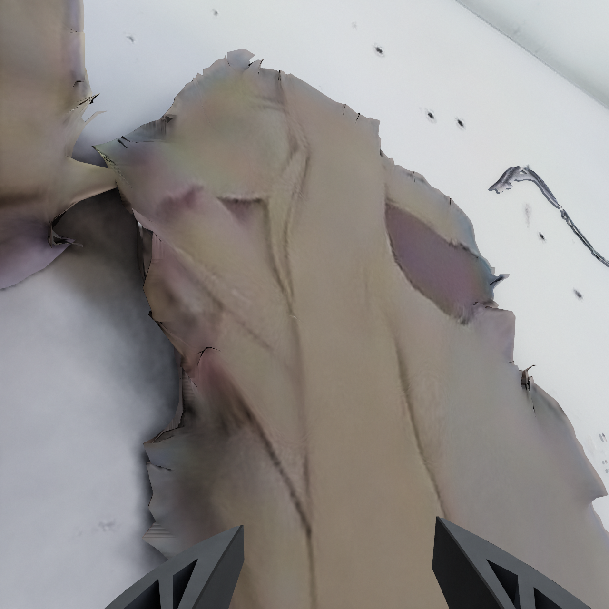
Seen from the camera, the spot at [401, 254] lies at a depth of 0.347 m.
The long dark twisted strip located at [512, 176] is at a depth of 0.563 m.
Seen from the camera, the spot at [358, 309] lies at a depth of 0.299 m.
